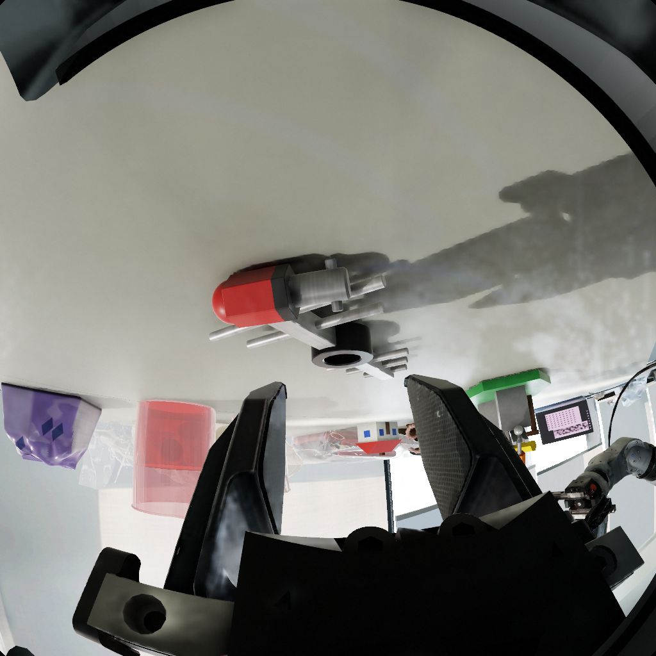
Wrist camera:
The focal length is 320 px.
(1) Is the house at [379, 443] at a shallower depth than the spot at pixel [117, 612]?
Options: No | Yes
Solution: No
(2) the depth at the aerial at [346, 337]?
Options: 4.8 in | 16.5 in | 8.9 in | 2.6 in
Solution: 4.8 in
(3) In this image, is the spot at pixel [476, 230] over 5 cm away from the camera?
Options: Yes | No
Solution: Yes
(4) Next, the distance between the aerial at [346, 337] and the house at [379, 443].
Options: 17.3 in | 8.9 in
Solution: 17.3 in
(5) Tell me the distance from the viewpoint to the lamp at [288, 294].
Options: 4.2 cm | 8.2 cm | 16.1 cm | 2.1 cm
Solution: 8.2 cm
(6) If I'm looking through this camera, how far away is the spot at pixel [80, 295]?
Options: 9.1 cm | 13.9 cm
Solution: 9.1 cm
